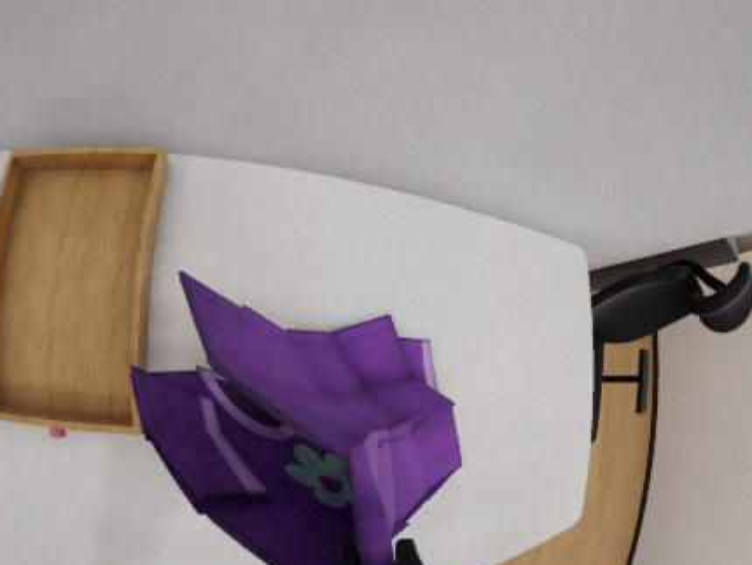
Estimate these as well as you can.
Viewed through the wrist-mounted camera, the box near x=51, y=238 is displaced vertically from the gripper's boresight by 0.14 m up.
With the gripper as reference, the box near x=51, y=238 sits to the left.
